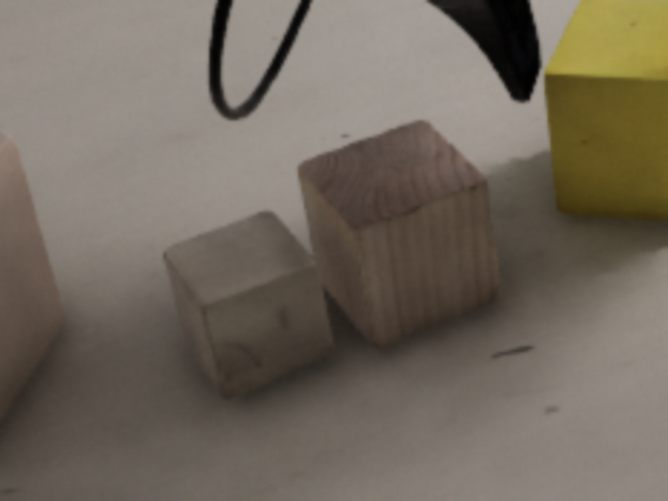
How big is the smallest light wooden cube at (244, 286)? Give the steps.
Physical size ≈ 5.4 cm
Endpoints: (222, 226), (278, 377)
Size in pixels = sqrt((278 - 222)^2 + (377 - 226)^2) = 161 px
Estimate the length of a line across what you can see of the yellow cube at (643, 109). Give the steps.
Physical size ≈ 8.2 cm
Endpoints: (643, 0), (643, 219)
Size in pixels = 219 - 0 = 219 px
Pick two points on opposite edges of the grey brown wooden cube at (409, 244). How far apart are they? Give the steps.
Physical size ≈ 6.8 cm
Endpoints: (371, 137), (437, 323)
Size in pixels = sqrt((437 - 371)^2 + (323 - 137)^2) = 197 px
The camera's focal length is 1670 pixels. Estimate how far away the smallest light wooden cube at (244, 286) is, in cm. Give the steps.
Depth = focal length * physical size / size in pixels = 1670 * 5.4 / 161 = 56.0 cm
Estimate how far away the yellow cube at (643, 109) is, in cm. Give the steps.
Depth = focal length * physical size / size in pixels = 1670 * 8.2 / 219 = 62.5 cm
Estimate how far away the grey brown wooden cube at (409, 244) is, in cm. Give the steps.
Depth = focal length * physical size / size in pixels = 1670 * 6.8 / 197 = 57.6 cm
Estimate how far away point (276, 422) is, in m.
0.535
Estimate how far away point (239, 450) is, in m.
0.525
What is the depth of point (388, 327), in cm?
55.8
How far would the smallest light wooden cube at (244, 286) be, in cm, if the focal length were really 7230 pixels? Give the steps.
Depth = focal length * physical size / size in pixels = 7230 * 5.4 / 161 = 242.5 cm
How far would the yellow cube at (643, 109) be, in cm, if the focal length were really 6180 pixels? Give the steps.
Depth = focal length * physical size / size in pixels = 6180 * 8.2 / 219 = 231.4 cm
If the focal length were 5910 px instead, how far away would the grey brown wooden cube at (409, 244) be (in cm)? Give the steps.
Depth = focal length * physical size / size in pixels = 5910 * 6.8 / 197 = 204.0 cm
